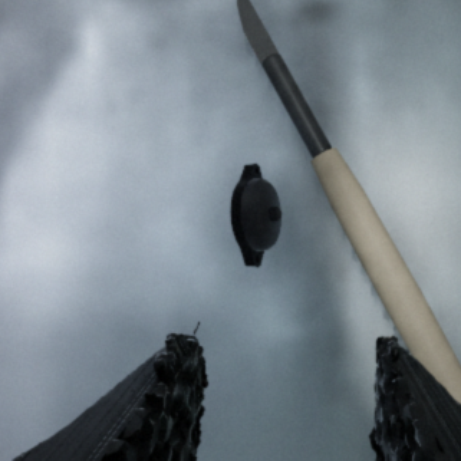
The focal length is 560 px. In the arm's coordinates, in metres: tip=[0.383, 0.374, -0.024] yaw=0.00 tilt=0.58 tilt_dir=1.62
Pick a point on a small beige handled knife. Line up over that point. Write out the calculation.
Small beige handled knife: pixel (415, 320)
Going straight down, the gripper lands at: (298, 331)
Gap right in the picture ≈ 0.030 m
Gap up in the picture ≈ 0.005 m
Picture right, in the arm's axes = (cos(yaw), sin(yaw)) = (cos(0.00), sin(0.00)) = (1.000, 0.000)
Picture up, in the arm's axes = (-sin(yaw), cos(yaw)) = (0.000, 1.000)
Move = gap right × picture right + gap up × picture up = 0.030 × (1.000, 0.000) + 0.005 × (0.000, 1.000) = (0.030, 0.005) m
New position = tip + move = (0.383, 0.374) + (0.030, 0.005) = (0.413, 0.379) m
Length of the move = √(0.030² + 0.005²) = 0.030 m
Lined up to begin with (within 0.02 m)? 0.030 ≥ 0.02, so no
